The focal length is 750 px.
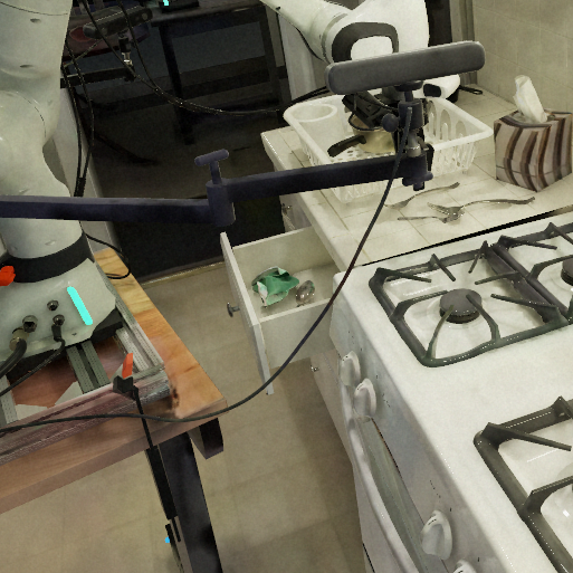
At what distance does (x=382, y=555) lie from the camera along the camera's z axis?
4.541ft

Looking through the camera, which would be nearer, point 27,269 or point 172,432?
point 172,432

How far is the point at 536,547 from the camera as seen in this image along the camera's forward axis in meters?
0.771

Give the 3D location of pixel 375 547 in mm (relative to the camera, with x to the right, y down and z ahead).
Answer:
(171, 480, 1440)

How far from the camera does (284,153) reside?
180.5 cm

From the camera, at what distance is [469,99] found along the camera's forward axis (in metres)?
1.913

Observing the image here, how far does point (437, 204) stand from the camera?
143.9 centimetres

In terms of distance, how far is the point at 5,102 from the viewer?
42.18 inches

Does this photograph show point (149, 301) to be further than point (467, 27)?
No

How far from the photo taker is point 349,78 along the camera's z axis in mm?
726

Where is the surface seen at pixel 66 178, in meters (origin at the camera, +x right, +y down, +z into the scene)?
(-0.813, -0.414, 2.887)

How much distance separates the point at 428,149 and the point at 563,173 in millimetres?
382

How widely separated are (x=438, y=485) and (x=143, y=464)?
5.221 feet

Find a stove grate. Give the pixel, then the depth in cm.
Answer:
(402,328), 111.8 cm

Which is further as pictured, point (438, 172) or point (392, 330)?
point (438, 172)

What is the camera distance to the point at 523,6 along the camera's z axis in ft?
5.373

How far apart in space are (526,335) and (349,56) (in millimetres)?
495

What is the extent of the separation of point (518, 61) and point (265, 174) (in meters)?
1.188
